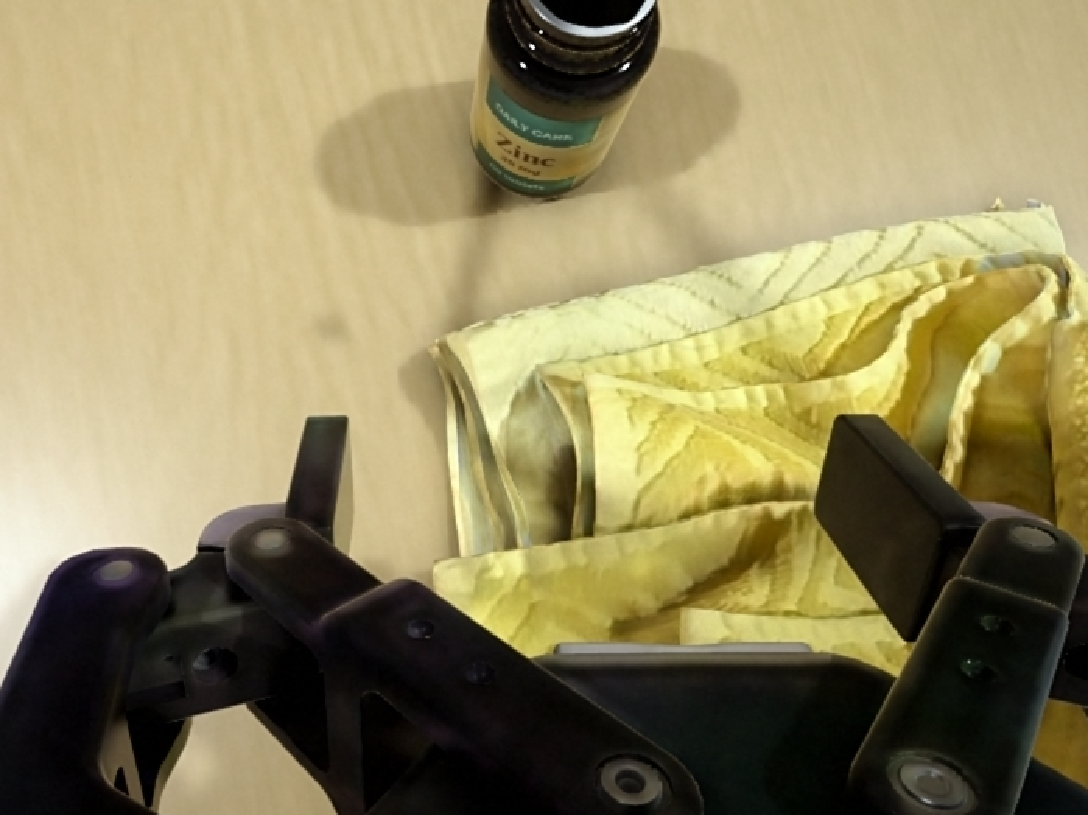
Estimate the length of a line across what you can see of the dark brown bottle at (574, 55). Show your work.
True size ≈ 4.5 cm
Edges: (485, 11), (639, 87)
Size in the image = √((639 − 485)² + (87 − 11)²) = 172 px
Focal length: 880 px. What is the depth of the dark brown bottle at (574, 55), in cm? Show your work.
Distance = focal length × true size ÷ size in the image = 880 × 4.5 ÷ 172 = 23.0 cm
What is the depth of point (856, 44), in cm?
30.7
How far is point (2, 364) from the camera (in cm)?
28.5
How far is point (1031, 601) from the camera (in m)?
0.10
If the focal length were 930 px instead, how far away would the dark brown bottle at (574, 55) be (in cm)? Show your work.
Distance = focal length × true size ÷ size in the image = 930 × 4.5 ÷ 172 = 24.3 cm
